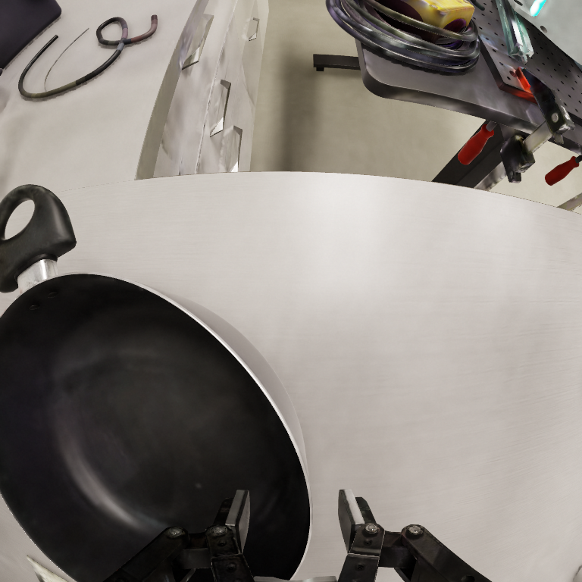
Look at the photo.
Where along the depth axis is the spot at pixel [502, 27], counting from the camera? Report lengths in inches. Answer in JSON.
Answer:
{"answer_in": 8.7}
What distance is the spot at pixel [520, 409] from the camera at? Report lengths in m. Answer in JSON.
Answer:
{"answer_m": 0.220}
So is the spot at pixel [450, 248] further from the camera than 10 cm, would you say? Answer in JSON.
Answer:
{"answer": true}
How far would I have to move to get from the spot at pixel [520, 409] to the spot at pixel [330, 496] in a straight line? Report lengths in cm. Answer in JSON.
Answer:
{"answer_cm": 20.4}
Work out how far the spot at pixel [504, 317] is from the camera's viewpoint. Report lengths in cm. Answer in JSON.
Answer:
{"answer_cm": 23.1}
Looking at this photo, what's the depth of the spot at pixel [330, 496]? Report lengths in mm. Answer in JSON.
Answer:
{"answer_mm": 214}
